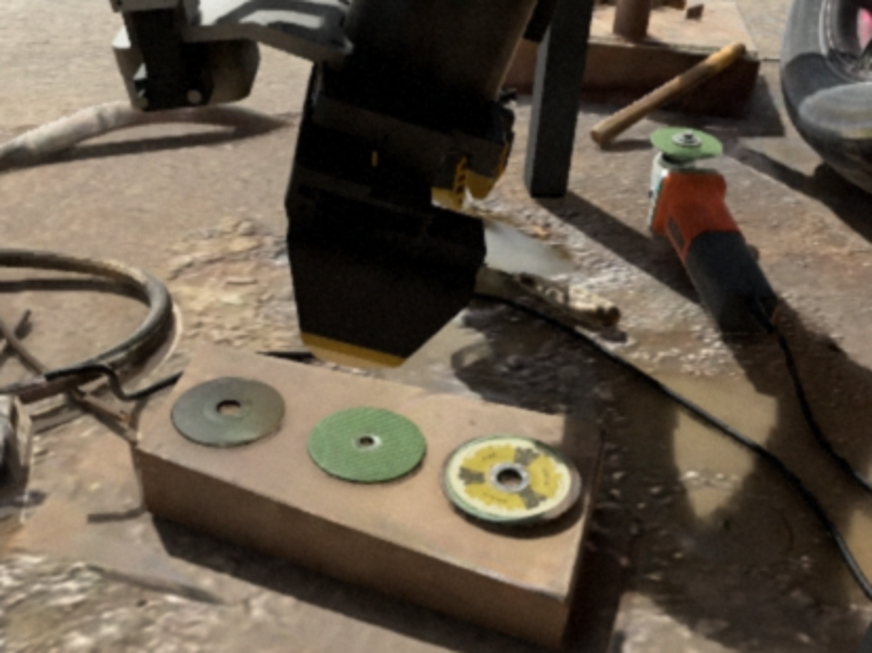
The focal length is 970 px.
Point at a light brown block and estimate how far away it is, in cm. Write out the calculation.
Pixel: (392, 552)
Opposite edges: (145, 433), (585, 538)
Size in the image = sqrt((585 - 145)^2 + (538 - 433)^2) = 452 px
Actual size ≈ 28.0 cm
Depth = focal length * actual size / size in the image = 970 * 28.0 / 452 = 60.1 cm
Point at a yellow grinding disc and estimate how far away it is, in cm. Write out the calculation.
Pixel: (550, 489)
Opposite edges: (438, 480), (580, 480)
Size in the image = 580 - 438 = 142 px
Actual size ≈ 8.6 cm
Depth = focal length * actual size / size in the image = 970 * 8.6 / 142 = 58.7 cm
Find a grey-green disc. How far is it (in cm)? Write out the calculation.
Pixel: (224, 430)
Opposite edges: (171, 412), (284, 412)
Size in the image = 284 - 171 = 113 px
Actual size ≈ 7.3 cm
Depth = focal length * actual size / size in the image = 970 * 7.3 / 113 = 62.7 cm
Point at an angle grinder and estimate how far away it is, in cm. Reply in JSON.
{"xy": [715, 245], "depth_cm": 89.0}
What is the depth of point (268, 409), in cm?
63.5
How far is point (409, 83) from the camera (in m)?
0.30
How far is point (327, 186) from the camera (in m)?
0.28
